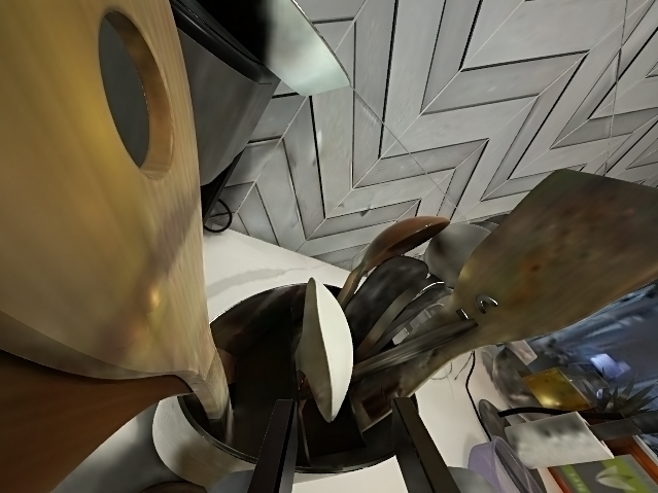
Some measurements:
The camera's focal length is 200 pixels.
For this image, determine the depth of the white utensil at pixel 316,351.
a) 15.7 centimetres
b) 9.4 centimetres
=> a
how far is it the point at 405,50 to the white utensil at pixel 316,351
a) 107.6 centimetres
b) 188.8 centimetres
c) 35.0 centimetres
d) 61.4 centimetres
=> c
How far away from the viewer does the reddish-brown spoon at pixel 410,229 sit?
a) 62.6 centimetres
b) 13.6 centimetres
c) 29.2 centimetres
d) 134.0 centimetres
=> b
Tell me: the point at 452,58 or the metal bowl at pixel 276,43, which is nearer the camera?
a) the point at 452,58
b) the metal bowl at pixel 276,43
=> b
Report the depth value at the wooden spatula at pixel 596,262.
a) 9.8 centimetres
b) 6.0 centimetres
c) 3.6 centimetres
d) 2.2 centimetres
=> a
Work out how far the point at 405,50 is from the camera's viewpoint.
a) 16.7 centimetres
b) 25.1 centimetres
=> b
How much is the distance from the reddish-brown spoon at pixel 410,229 to the paper towel holder at pixel 539,449?
a) 255.4 centimetres
b) 69.9 centimetres
c) 133.6 centimetres
d) 36.5 centimetres
=> b
How far away does the point at 648,72 sit from the point where this was shot?
a) 70.7 centimetres
b) 8.5 centimetres
c) 17.2 centimetres
d) 34.9 centimetres
=> d
